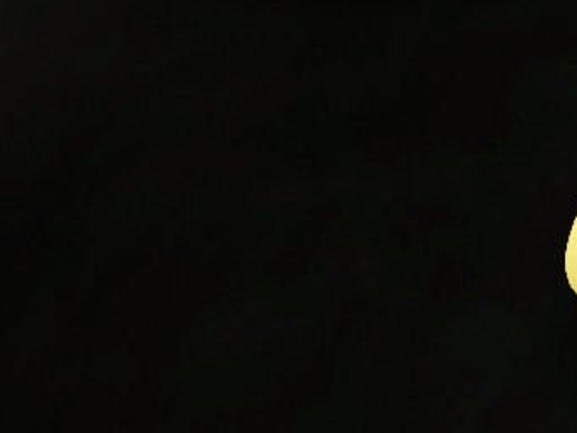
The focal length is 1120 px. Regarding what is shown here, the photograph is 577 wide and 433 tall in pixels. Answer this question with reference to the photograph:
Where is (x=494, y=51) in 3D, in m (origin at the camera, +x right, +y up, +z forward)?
(0.040, 0.032, 0.216)

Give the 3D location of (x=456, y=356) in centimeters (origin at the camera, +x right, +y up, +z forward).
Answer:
(2.8, -2.3, 18.6)

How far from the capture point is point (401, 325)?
7.62 inches

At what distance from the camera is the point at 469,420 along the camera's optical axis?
0.589 ft

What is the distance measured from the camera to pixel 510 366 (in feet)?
0.59

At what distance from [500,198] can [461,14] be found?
0.05 m

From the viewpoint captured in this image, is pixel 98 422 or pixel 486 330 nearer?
pixel 486 330

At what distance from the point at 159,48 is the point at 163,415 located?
0.09m

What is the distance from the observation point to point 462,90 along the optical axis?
21.4cm

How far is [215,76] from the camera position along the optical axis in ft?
0.80

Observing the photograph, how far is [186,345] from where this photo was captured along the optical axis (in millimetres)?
210

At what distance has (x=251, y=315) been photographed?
8.17 inches

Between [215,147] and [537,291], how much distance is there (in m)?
0.08

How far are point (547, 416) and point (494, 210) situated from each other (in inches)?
1.60

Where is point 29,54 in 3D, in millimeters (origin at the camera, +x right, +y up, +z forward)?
(-60, 38, 271)

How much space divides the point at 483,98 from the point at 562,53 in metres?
0.02

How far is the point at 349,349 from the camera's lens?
19.5cm

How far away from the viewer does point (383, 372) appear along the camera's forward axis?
190 millimetres

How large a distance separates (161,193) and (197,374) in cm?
4.3
